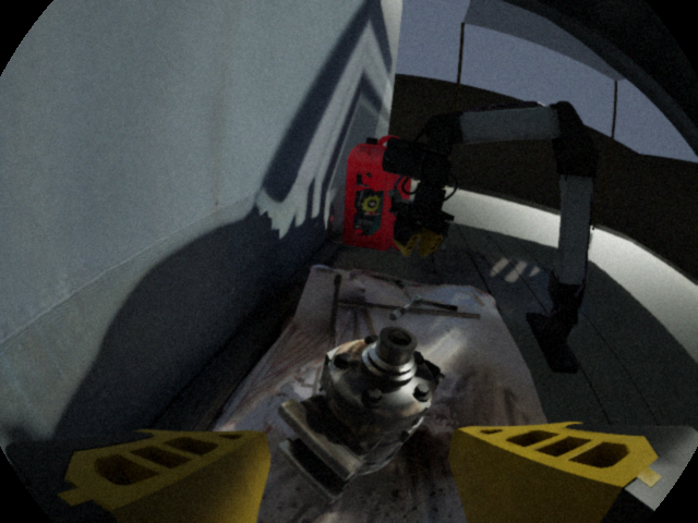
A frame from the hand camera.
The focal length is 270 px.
### Please determine whether the surface at <223, 421> is closer to the camera than the surface at <408, 382>. Answer in JSON.
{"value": false}

### Say the depth of the grey metal machine component at pixel <380, 373>. Measure in cm. Answer in JSON.
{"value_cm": 19.0}

### the surface at <441, 500> further from lens than the surface at <495, 363>
Answer in JSON.
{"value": false}

### Camera distance of the surface at <459, 434> (cm)? Answer in JSON.
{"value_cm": 6.5}

